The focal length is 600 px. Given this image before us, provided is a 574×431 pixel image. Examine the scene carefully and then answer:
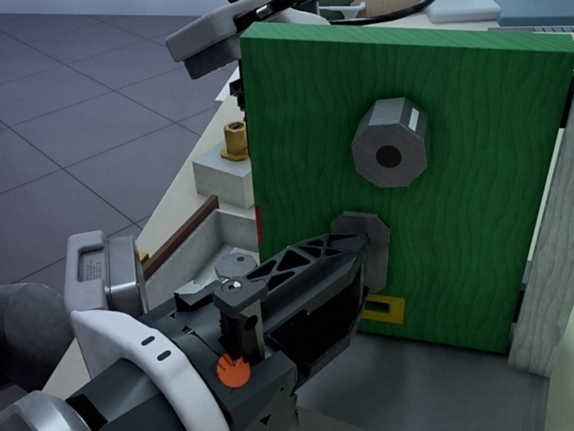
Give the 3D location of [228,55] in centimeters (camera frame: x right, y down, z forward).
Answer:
(-3.2, -8.8, 32.8)

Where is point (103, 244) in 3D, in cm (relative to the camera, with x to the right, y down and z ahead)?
(-7.9, 1.3, 25.8)

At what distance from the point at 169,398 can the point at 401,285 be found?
0.487ft

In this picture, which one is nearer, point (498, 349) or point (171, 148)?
point (498, 349)

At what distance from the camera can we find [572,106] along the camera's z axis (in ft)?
0.735

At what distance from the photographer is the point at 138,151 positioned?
7.206 feet

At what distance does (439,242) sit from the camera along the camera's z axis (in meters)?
0.279

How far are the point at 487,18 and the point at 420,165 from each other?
1260 mm

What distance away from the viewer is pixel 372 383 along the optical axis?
0.990ft

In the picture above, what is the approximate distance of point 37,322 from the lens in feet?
1.873

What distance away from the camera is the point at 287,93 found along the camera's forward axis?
0.839ft

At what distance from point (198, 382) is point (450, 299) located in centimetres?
15.3

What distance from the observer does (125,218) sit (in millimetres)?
1843

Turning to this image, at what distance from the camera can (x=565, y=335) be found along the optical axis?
38.8cm

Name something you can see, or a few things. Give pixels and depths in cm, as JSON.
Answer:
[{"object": "grey octagonal cylinder", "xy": [380, 136], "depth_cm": 22.7}]

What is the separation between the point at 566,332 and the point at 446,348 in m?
0.122

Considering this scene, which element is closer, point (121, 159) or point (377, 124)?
point (377, 124)

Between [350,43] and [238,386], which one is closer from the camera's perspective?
[238,386]
